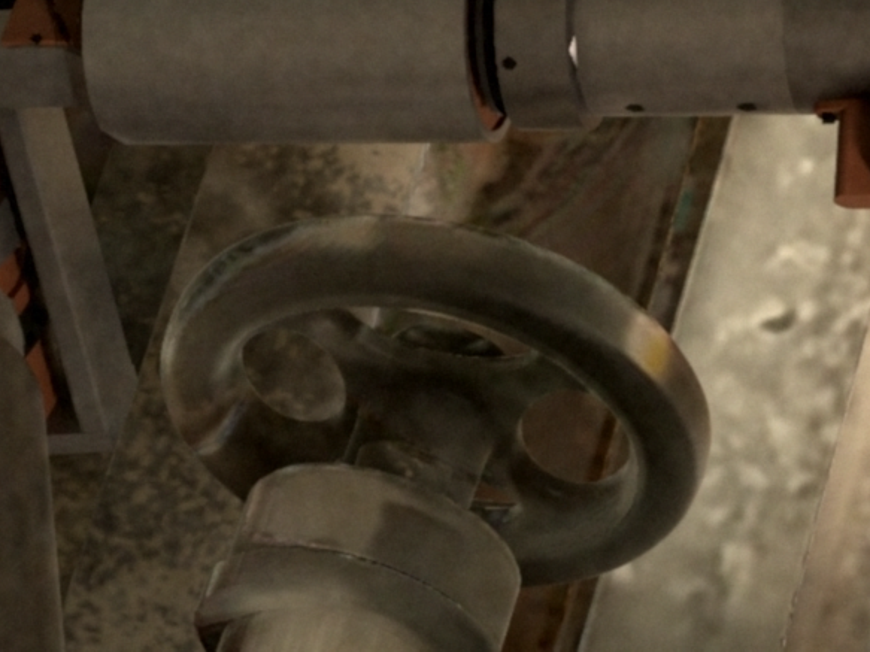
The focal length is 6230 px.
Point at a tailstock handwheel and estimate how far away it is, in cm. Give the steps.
Location: (449, 409)
Edge pixels: (174, 307), (707, 469)
Size in pixels = sqrt((707 - 174)^2 + (469 - 307)^2) = 557 px
Real size ≈ 15.3 cm
Depth = focal length * real size / size in pixels = 6230 * 15.3 / 557 = 171.1 cm
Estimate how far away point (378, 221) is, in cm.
168.3
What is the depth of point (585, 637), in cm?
188.6
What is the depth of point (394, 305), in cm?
168.2
